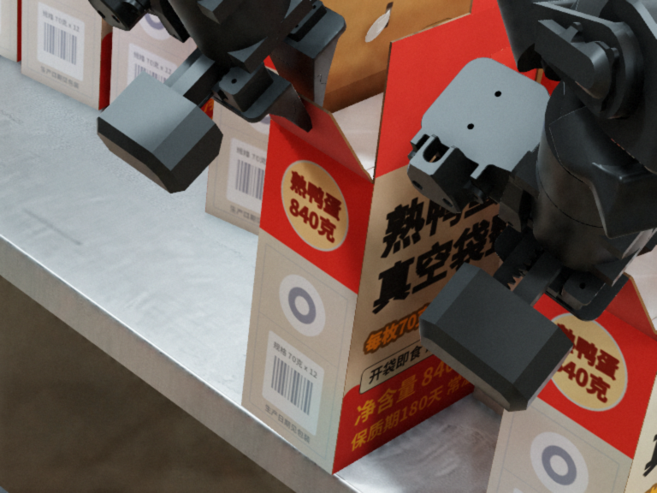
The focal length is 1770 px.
Operator: How far is the point at (398, 72) from the point at (235, 8) (inches)? Tell me briefly.
Robot: I'd say 5.0 inches.
Operator: Looking at this photo, is the point at (14, 377) farther from the camera than the point at (225, 249)? Return a boolean.
Robot: true
Operator: Can you measure the point at (21, 453) to the point at (14, 377) (inches)? Tell me briefly.
Robot: Roughly 6.1 inches in a straight line.
Operator: What is the distance between the camera and the point at (235, 8) (inches)? Tell me briefly.
Robot: 34.0 inches from the camera.
Operator: Estimate the camera's range to the point at (236, 446). Give it in inches. Tell me briefly.
Robot: It's 46.4 inches away.
Operator: So how far away from us is the point at (398, 72) in this picture (inches)? Tell me briefly.
Robot: Looks like 37.7 inches.
Operator: Depth estimate for the point at (21, 453), please. Give it in inches. Tell me briefly.
Robot: Roughly 89.3 inches from the viewpoint.
